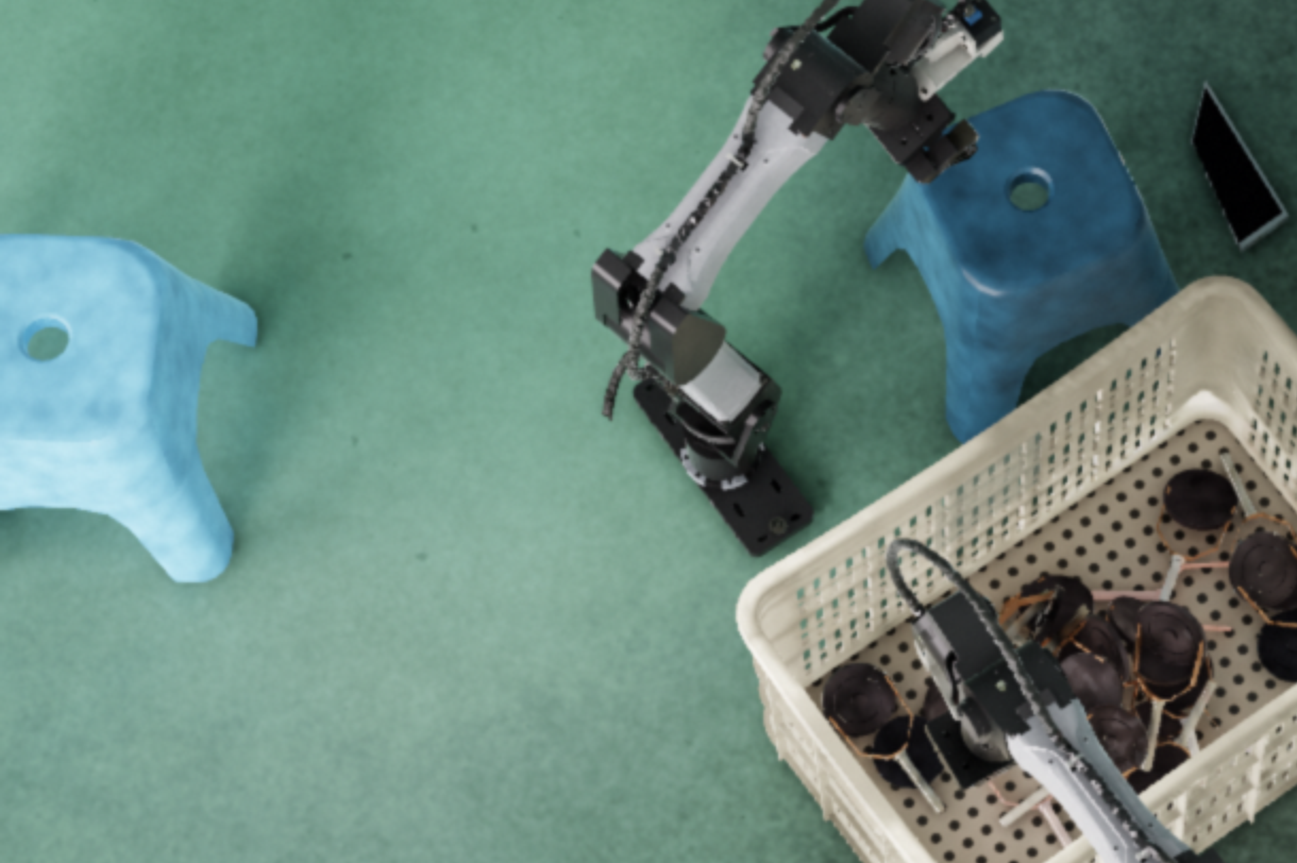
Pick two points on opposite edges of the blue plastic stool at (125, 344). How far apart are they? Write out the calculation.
True size ≈ 24.8 cm
Endpoints: (119, 522), (130, 240)
Apparent size = √((130 − 119)² + (522 − 240)²) = 282 px
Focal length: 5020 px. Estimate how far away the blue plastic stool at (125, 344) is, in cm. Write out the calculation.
Depth = focal length × true size / apparent size = 5020 × 24.8 / 282 = 441.5 cm
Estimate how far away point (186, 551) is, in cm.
442.6
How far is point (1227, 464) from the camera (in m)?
4.48
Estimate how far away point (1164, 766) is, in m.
4.38
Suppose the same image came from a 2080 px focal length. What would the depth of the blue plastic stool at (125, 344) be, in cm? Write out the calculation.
Depth = focal length × true size / apparent size = 2080 × 24.8 / 282 = 182.9 cm
